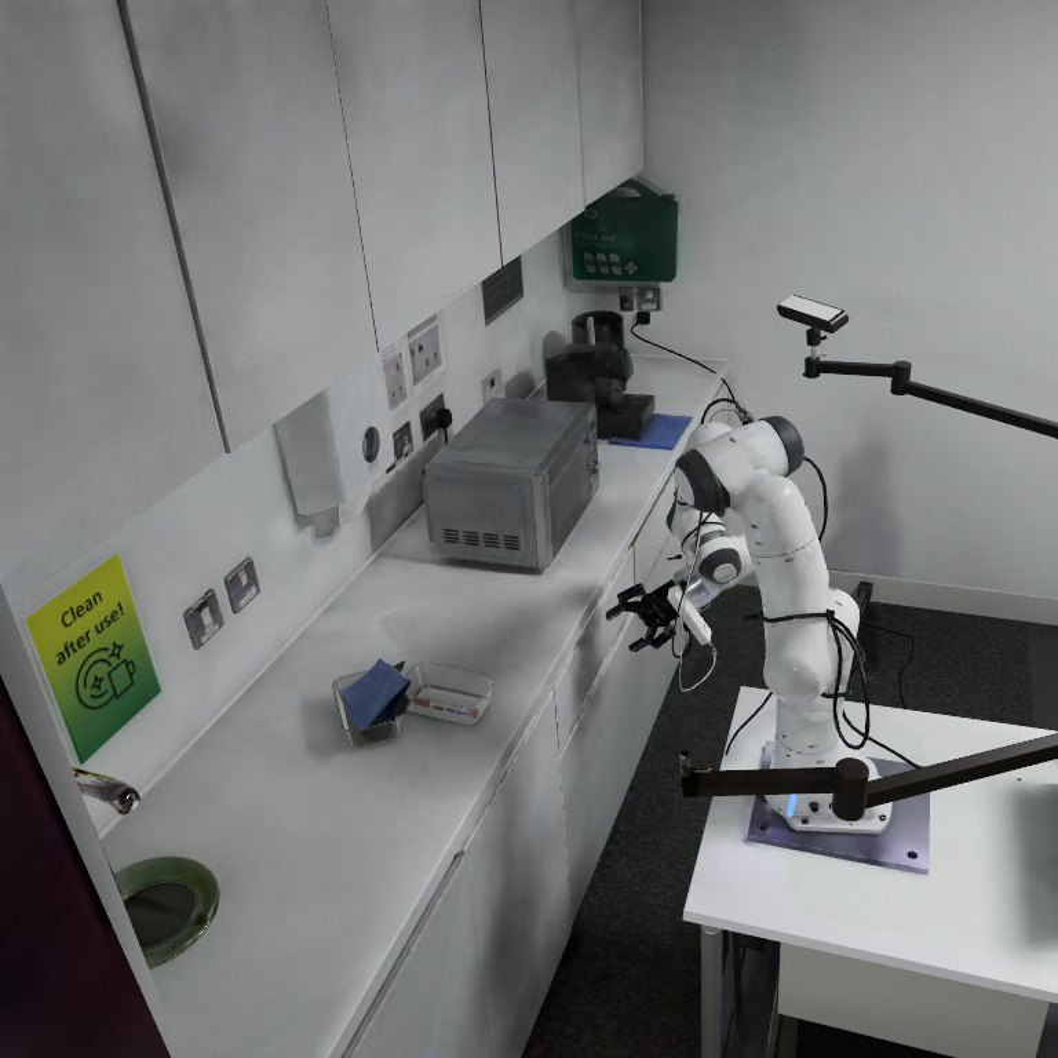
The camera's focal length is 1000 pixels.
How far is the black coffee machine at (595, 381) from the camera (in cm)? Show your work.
Real span ≈ 34.7 cm
Opposite edges: (559, 348), (645, 428)
Span in the image = √((645 - 559)² + (428 - 348)²) = 117 px
Distance = focal length × real span / span in the image = 1000 × 34.7 / 117 = 296.6 cm
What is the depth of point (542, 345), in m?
3.376
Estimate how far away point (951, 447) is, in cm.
334.7
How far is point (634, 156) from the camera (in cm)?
315.8
